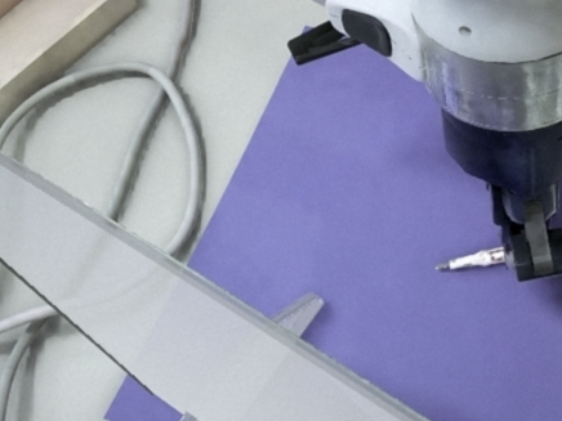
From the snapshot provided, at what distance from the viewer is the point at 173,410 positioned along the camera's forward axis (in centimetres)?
62.9

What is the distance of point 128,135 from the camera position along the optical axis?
0.758 m

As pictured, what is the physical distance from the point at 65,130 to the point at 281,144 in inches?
6.42

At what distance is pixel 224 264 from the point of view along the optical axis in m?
0.680

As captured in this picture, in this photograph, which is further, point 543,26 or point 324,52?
point 324,52

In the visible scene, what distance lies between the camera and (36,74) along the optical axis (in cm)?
78.5

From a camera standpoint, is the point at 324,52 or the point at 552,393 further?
the point at 552,393

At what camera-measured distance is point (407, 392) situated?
60.8cm

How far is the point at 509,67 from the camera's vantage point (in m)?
0.430

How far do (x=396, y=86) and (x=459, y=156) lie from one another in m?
0.217

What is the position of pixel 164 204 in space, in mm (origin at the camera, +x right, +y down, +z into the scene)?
(-78, -4, 719)

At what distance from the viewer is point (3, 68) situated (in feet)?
2.678

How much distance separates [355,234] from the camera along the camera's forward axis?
0.672m

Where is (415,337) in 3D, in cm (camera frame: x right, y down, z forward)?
(7.9, 7.4, 62.5)

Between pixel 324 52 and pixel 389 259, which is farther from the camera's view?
pixel 389 259

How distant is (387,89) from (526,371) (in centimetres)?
22.4

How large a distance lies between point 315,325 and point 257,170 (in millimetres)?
124

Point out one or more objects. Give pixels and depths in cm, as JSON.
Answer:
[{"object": "clear acrylic partition", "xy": [271, 420], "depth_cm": 34.0}]
